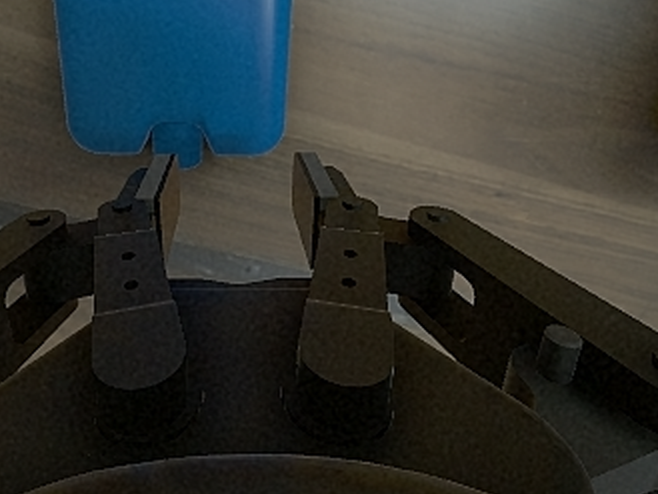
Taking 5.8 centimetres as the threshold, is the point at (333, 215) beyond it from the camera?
yes
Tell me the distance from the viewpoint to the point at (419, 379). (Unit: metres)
roughly 0.076 metres
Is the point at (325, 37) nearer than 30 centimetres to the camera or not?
yes
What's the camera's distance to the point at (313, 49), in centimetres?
roughly 19.0 centimetres
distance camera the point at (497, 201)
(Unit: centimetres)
roughly 24.5 centimetres
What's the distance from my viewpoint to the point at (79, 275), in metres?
roughly 0.104 metres
